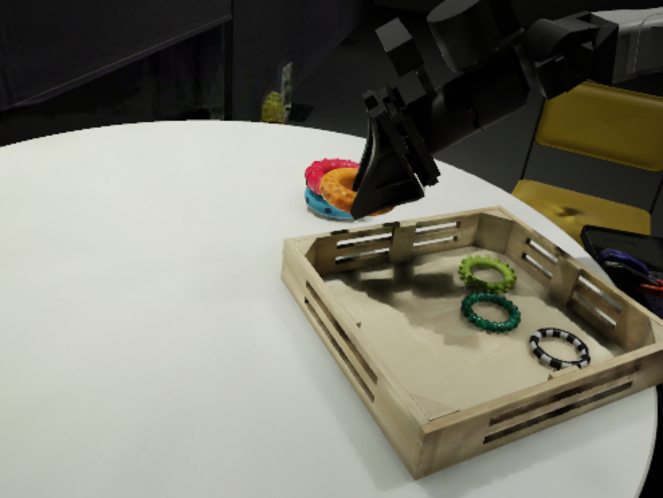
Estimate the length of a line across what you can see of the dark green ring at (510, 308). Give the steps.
Real size: about 6.3 cm
Edges: (461, 304), (520, 321)
Size in pixels = sqrt((520 - 461)^2 + (321 - 304)^2) = 61 px
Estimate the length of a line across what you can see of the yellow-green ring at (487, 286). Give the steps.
Real size: about 6.9 cm
Edges: (457, 270), (516, 277)
Size in pixels = sqrt((516 - 457)^2 + (277 - 270)^2) = 59 px
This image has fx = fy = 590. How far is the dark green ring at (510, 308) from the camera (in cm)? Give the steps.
Distance = focal length * real size / size in pixels = 590 * 6.3 / 61 = 60.9 cm
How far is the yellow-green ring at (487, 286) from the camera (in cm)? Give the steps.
Distance = focal length * real size / size in pixels = 590 * 6.9 / 59 = 69.0 cm
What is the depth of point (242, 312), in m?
0.607
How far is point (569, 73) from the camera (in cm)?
53.2
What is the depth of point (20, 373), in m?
0.502
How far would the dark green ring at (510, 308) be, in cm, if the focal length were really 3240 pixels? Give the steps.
Distance = focal length * real size / size in pixels = 3240 * 6.3 / 61 = 334.6 cm
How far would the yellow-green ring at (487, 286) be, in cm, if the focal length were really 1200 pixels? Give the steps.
Distance = focal length * real size / size in pixels = 1200 * 6.9 / 59 = 140.3 cm
